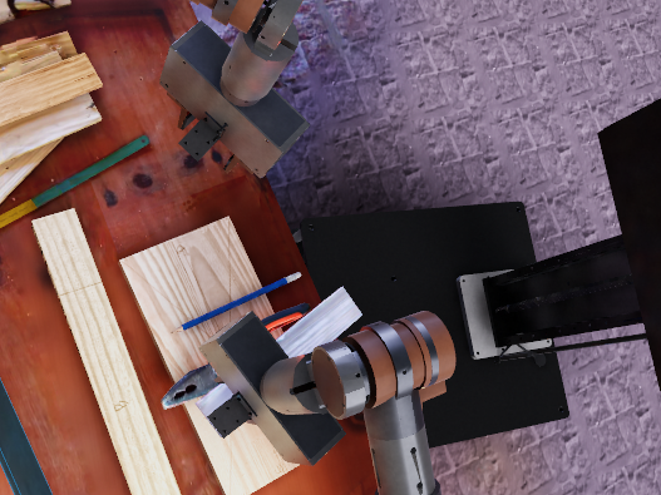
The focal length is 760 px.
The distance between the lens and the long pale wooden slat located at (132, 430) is 84.3 centimetres.
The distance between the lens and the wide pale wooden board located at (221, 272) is 91.7 centimetres.
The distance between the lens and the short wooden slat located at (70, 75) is 89.5 centimetres.
